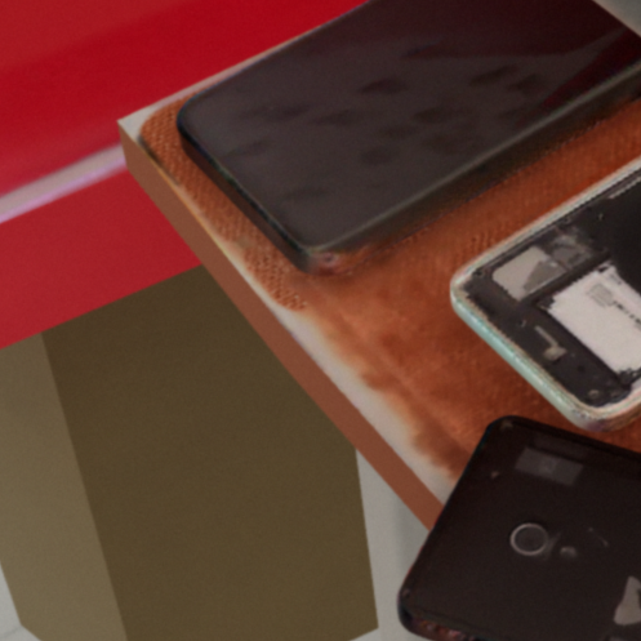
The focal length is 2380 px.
[request] The dark glossy touchscreen near 450,93 and pixel 413,191: distance (inches)?
[reply] roughly 1.7 in
[request] Distance of the dark glossy touchscreen near 450,93 from the lens (inches)?
[reply] roughly 28.9 in
[request] What's the difference between how far pixel 294,53 is and how far pixel 562,462 is from the camera (inches)?
[reply] roughly 4.4 in
[request] For this photo, is pixel 219,128 or pixel 609,497 closer to the camera?
[reply] pixel 609,497
[request] I'd like the distance from the camera to pixel 413,191. [inches]
[reply] roughly 27.9 in
[request] What's the 3D distance pixel 609,497 to pixel 294,53 (inches)?
[reply] roughly 7.8 in
